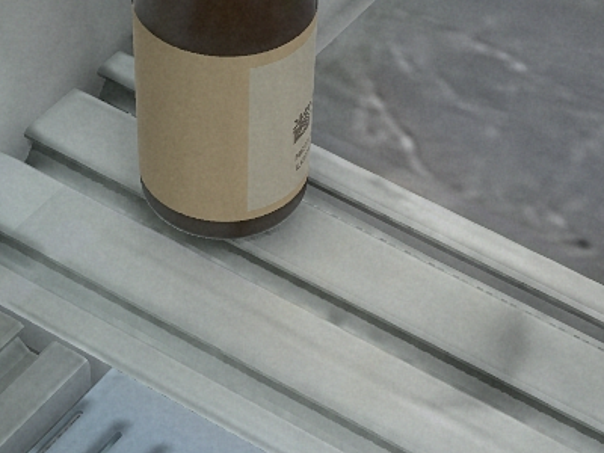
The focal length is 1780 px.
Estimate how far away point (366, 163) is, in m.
0.468
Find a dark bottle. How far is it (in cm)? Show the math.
Location: (225, 141)
Opposite edges: (134, 82), (313, 86)
Apparent span = √((313 − 134)² + (86 − 82)²) = 179 px
Actual span ≈ 4.1 cm
Depth = focal length × actual span ÷ apparent span = 1780 × 4.1 ÷ 179 = 40.8 cm
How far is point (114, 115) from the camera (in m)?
0.466
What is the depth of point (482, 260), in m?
0.442
